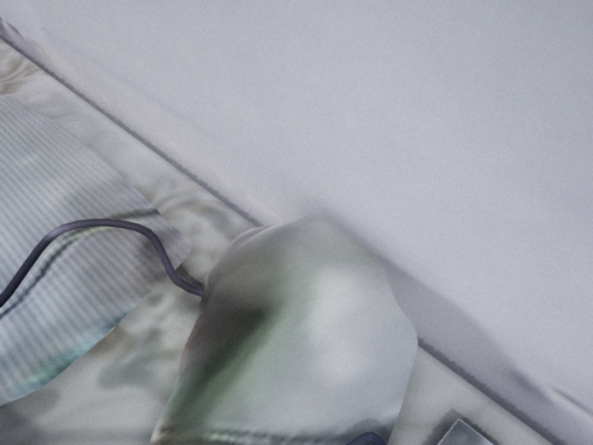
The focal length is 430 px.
Let me know the depth of the surface at column 220, row 425. Measure in mm.
Roughly 154 mm from the viewpoint.
Estimate depth: the surface at column 361, row 365. Measure in mm.
It's about 159 mm away.
How far would I have to move to get from the surface at column 30, row 311 to the surface at column 220, row 425 in a straight line? Measure in mm.
Around 109 mm, point to point.
Give the depth of the surface at column 30, row 311 relative to the camera. Measure in mm.
Approximately 195 mm.
Estimate depth: the surface at column 78, row 369. Measure in mm.
Around 189 mm.
